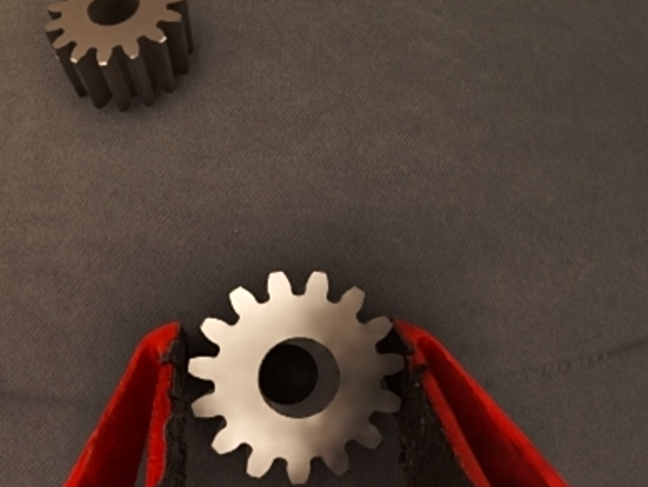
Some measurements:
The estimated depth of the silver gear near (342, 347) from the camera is 88 millimetres.
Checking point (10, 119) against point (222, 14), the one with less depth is point (10, 119).
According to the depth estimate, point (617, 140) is 158 millimetres from the camera.
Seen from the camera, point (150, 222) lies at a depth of 120 millimetres.
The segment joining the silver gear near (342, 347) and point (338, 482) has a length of 49 millimetres.
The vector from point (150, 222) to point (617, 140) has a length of 173 millimetres.
